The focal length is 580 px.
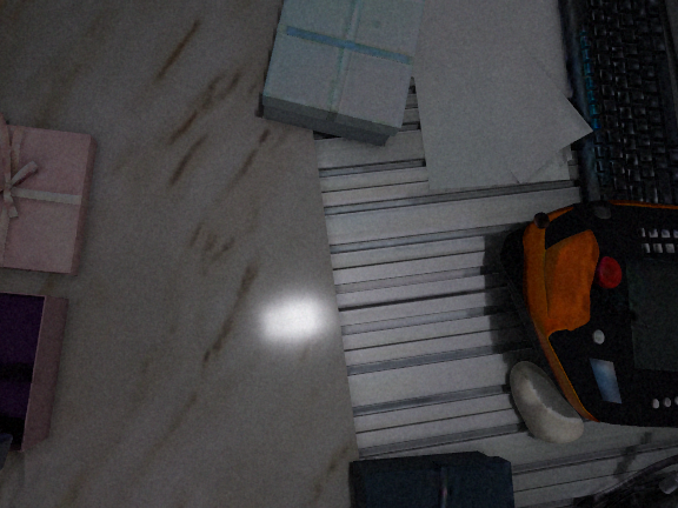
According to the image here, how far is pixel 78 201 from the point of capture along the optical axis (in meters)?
0.588

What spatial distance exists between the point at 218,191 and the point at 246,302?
129 mm

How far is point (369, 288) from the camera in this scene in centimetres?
66.8

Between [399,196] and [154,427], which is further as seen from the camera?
[399,196]

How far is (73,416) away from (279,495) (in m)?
0.230

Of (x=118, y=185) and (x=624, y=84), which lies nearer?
(x=118, y=185)

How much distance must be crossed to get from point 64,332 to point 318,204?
306mm

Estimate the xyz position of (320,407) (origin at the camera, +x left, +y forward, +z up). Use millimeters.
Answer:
(20, 625, -166)

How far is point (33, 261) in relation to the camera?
0.574 metres

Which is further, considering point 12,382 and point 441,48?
point 441,48

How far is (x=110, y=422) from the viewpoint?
590 millimetres

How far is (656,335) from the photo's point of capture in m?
0.599

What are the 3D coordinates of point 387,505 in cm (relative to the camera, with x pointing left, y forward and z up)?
(-4.6, 55.2, -23.9)

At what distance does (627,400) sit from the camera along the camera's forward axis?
56.6 centimetres

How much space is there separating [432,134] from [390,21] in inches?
5.45

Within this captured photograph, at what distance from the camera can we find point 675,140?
716mm

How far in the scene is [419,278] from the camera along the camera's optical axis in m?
0.679
